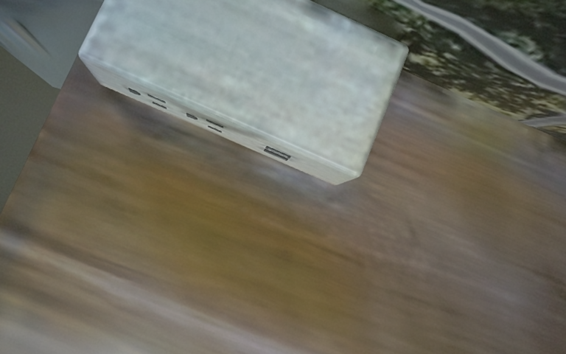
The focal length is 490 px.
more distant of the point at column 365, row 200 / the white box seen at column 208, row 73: the point at column 365, row 200
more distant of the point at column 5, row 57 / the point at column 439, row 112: the point at column 5, row 57
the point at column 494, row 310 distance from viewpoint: 282mm
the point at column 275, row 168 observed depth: 273mm
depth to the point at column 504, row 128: 292mm
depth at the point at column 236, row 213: 268mm
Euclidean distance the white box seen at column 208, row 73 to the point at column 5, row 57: 1068mm
